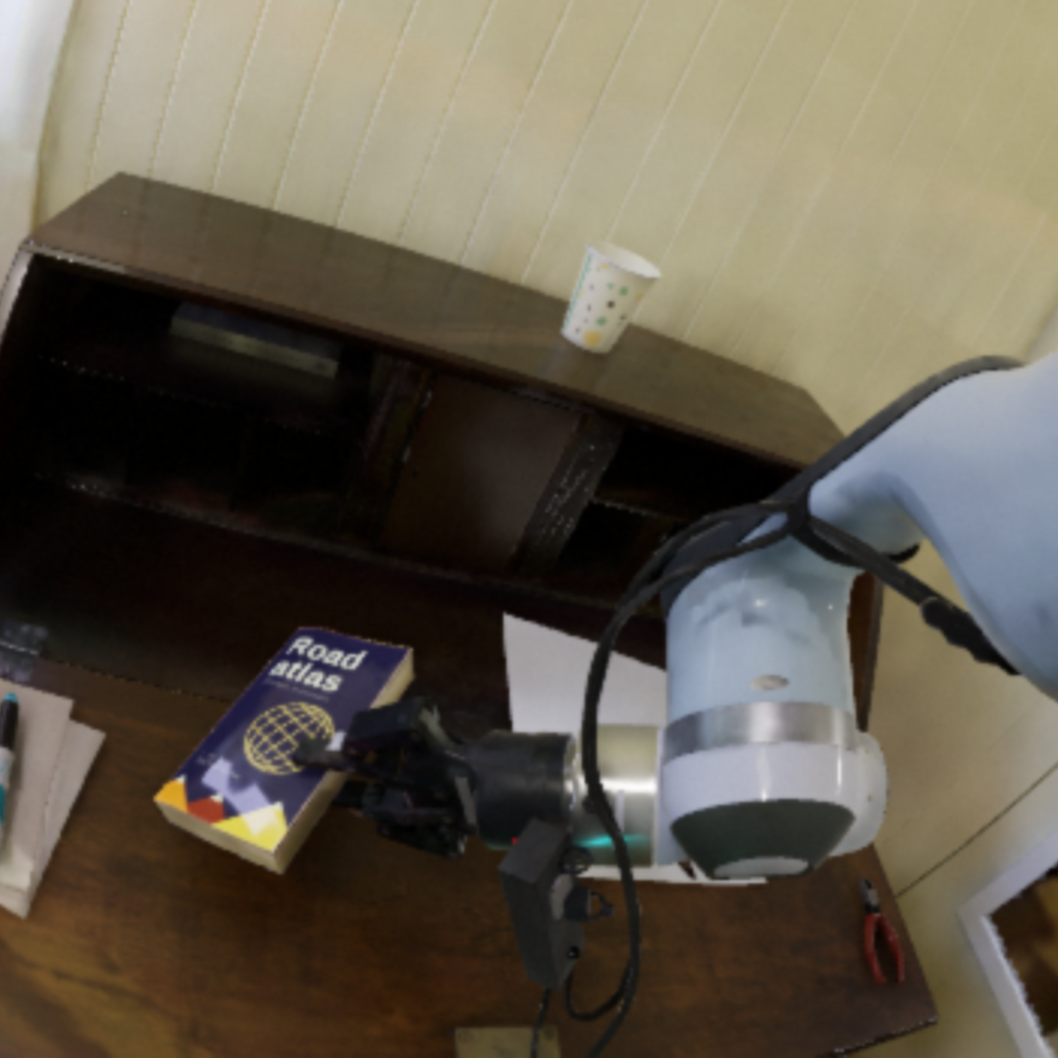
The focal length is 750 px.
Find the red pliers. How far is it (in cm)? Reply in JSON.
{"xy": [869, 932], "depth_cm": 61.6}
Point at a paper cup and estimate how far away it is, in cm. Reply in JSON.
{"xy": [616, 290], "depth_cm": 78.7}
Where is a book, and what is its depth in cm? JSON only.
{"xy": [293, 691], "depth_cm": 50.2}
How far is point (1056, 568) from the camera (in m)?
0.14
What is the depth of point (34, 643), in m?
0.52
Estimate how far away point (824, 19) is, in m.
0.80
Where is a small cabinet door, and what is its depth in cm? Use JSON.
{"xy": [444, 510], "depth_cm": 80.2}
